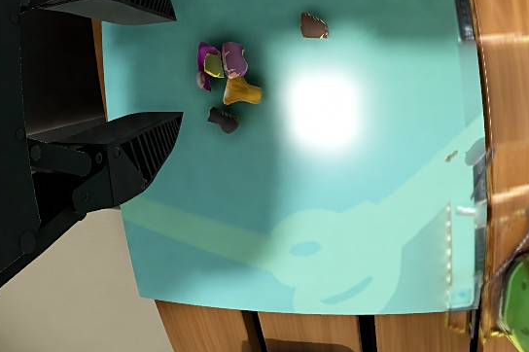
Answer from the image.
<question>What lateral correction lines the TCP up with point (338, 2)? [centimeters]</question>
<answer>Right by 8.5 centimeters</answer>
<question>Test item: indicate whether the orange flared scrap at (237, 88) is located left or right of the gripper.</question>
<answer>Right</answer>
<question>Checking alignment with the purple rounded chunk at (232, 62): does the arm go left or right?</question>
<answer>Right</answer>
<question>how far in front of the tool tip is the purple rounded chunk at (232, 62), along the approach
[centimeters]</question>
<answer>About 2.2 centimeters</answer>
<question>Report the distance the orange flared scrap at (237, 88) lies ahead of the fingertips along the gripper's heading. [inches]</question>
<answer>About 0.8 inches</answer>
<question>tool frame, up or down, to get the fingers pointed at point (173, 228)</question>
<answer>Down</answer>
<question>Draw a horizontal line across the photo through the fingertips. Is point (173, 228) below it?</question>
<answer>Yes</answer>
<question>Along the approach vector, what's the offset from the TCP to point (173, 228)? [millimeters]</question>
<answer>About 32 millimeters</answer>
